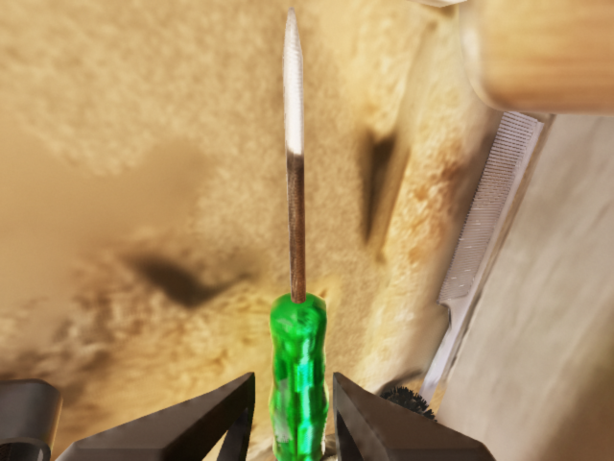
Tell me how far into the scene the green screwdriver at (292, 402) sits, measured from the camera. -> 0.121 metres
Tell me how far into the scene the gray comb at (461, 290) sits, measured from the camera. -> 0.197 metres
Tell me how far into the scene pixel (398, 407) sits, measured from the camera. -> 0.074 metres
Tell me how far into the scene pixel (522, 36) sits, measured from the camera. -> 0.102 metres
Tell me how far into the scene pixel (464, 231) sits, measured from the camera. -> 0.174 metres
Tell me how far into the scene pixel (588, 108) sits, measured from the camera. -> 0.110 metres
